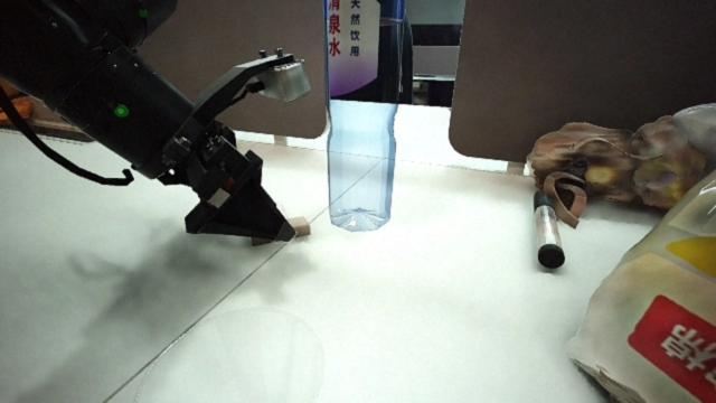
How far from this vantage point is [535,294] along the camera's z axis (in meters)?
0.223

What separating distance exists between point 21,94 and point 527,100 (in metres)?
1.164

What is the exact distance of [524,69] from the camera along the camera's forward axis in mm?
409

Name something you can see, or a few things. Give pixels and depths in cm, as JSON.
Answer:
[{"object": "marker pen", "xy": [540, 200], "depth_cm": 33.2}, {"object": "brown bag", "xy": [573, 175], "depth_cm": 34.4}, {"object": "blue water bottle", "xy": [358, 85], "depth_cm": 24.2}]

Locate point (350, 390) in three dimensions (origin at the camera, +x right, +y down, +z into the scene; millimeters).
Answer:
(-4, 92, 156)

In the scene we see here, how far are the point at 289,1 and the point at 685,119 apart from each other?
0.501m

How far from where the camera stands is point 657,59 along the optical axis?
359 millimetres

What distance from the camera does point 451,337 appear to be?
0.187 metres

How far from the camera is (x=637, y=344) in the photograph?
0.486 feet

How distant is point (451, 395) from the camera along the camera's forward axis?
0.506 feet

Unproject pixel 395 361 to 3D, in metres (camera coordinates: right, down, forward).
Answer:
(0.020, 0.085, 0.172)

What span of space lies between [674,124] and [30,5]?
497 millimetres

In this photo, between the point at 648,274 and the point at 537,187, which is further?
the point at 537,187

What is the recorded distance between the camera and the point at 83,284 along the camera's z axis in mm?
223

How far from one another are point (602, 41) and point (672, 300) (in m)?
0.353

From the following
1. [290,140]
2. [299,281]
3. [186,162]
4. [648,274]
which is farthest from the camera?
[290,140]

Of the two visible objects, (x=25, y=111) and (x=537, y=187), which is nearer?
(x=537, y=187)

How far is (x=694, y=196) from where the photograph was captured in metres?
0.166
